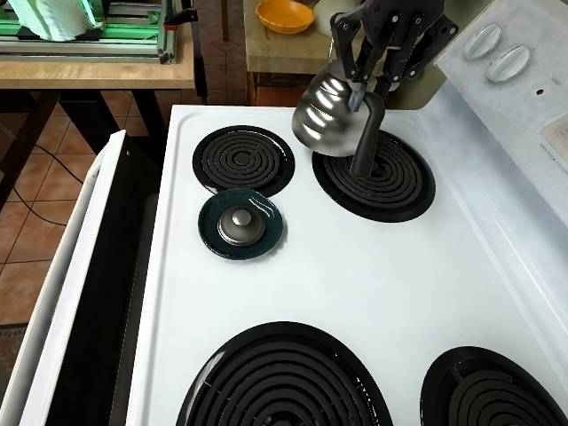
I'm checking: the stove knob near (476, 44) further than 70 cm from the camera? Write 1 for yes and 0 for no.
0
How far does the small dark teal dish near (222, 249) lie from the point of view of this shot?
37 cm
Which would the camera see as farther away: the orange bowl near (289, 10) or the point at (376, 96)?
the orange bowl near (289, 10)
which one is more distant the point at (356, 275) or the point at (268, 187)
the point at (268, 187)
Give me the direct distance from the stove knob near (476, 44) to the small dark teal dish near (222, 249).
55 cm
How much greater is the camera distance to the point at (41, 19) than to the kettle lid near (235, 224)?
14 cm
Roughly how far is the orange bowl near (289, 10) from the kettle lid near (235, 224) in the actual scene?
81 cm
